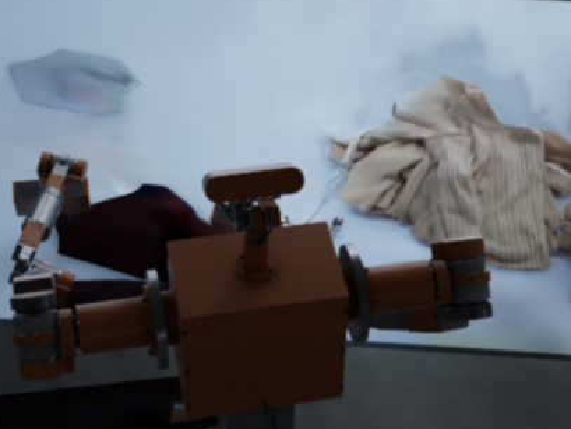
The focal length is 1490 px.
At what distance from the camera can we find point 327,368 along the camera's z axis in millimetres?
2477

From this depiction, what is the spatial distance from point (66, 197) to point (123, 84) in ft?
1.97

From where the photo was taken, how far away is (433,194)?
3.31m

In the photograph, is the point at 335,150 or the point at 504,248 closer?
the point at 504,248

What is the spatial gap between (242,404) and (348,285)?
0.27m

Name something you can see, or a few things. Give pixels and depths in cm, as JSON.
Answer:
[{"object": "dark stool", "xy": [157, 417], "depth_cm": 320.1}, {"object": "flat grey sheet", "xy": [88, 91], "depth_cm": 361.3}, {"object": "piled beige cloth", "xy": [434, 118], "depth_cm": 339.3}]

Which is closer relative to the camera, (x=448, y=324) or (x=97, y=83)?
(x=448, y=324)

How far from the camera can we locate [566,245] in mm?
3273

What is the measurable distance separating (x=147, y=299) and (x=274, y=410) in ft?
1.10

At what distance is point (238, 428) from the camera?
2587 mm

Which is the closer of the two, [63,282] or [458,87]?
[63,282]

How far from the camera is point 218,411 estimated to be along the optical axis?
8.210 ft

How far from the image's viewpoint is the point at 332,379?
250.1cm

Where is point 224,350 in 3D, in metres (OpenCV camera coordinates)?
(-0.099, 0.218, 2.393)

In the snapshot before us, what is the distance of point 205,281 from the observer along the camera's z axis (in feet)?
7.80

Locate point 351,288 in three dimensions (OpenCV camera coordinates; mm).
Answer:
(108, 122, 2446)

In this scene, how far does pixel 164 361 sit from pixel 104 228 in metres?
0.94

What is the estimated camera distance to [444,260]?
2504 mm
